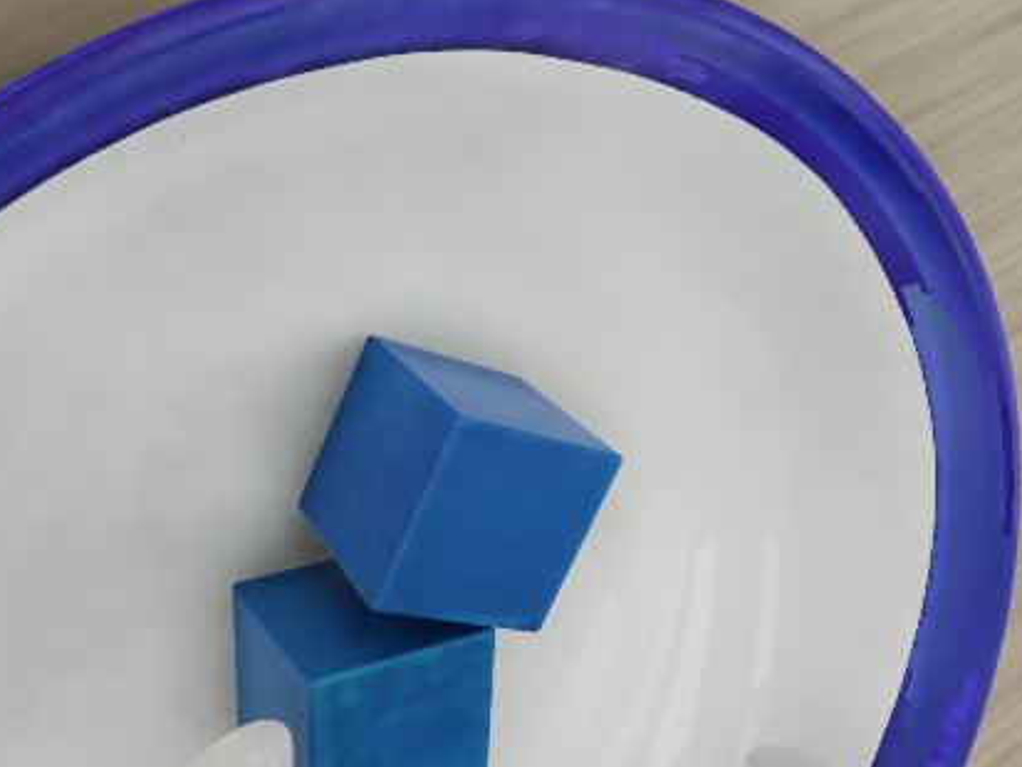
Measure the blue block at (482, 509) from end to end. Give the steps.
True span ≈ 2.7 cm
Edges: (323, 442), (578, 549)
Span in the image = √((578 − 323)² + (549 − 442)²) = 277 px
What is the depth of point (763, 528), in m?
0.138
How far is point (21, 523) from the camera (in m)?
0.102
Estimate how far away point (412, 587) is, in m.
0.102
